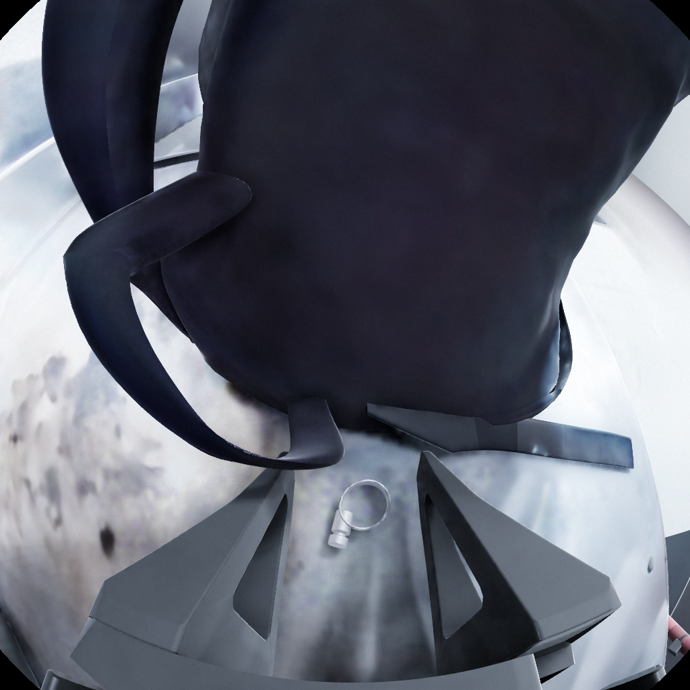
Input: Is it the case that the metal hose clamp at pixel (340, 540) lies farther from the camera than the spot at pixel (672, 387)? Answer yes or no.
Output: no
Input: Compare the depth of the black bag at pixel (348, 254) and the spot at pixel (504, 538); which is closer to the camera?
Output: Between the black bag at pixel (348, 254) and the spot at pixel (504, 538), the one more in the foreground is the spot at pixel (504, 538).
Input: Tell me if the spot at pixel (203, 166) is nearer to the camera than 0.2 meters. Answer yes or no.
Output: yes
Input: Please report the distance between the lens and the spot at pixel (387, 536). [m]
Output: The depth of the spot at pixel (387, 536) is 0.103 meters.
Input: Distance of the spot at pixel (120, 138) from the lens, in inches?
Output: The estimated depth of the spot at pixel (120, 138) from the camera is 2.8 inches.
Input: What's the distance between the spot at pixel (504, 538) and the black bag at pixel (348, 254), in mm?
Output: Measured in 3D, the distance from the spot at pixel (504, 538) to the black bag at pixel (348, 254) is 86 millimeters.
